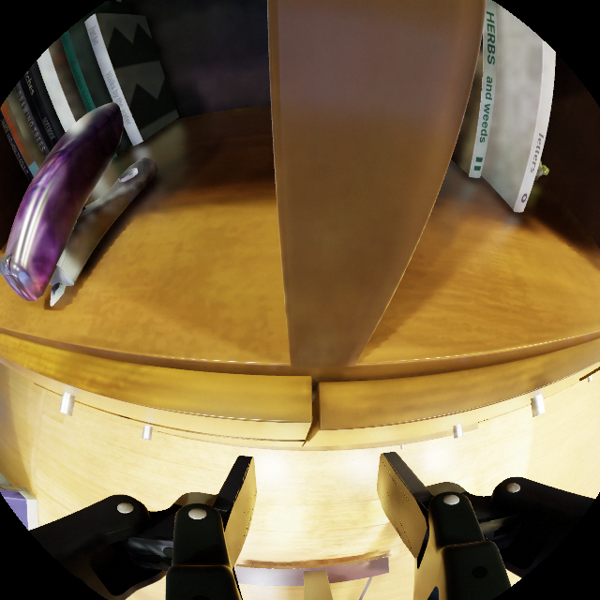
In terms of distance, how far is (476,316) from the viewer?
75mm

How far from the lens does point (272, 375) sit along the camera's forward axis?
7.5cm

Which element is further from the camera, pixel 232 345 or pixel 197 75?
pixel 197 75

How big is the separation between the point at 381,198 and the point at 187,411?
0.077 meters

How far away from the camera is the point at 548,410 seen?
2.948 ft

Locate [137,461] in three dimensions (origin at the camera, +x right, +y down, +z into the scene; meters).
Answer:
(-0.809, 0.805, 0.844)

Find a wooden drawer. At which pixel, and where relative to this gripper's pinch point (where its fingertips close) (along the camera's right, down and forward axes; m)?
(224, 407), offset (-0.031, -0.039, -0.017)

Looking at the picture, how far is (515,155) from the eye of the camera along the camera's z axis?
9.9cm

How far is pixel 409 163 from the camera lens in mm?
20

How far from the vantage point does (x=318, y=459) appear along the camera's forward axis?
91.8 centimetres

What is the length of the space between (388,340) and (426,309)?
20 millimetres

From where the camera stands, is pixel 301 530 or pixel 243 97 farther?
pixel 301 530

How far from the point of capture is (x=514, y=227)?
0.113m

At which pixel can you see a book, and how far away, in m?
(151, 110), 0.204 m

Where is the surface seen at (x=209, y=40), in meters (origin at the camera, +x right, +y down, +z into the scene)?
(-0.120, -0.344, 0.177)

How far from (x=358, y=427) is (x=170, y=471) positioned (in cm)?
125.8

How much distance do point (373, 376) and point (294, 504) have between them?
3.656ft

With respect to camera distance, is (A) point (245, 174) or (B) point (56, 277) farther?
(A) point (245, 174)

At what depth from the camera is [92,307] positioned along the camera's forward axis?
0.251ft
